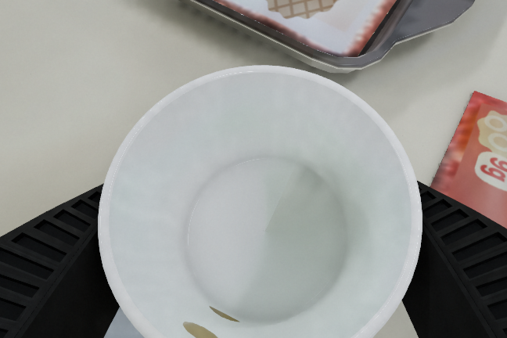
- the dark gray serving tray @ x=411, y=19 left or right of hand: right
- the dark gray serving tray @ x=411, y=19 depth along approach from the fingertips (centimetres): 8.9
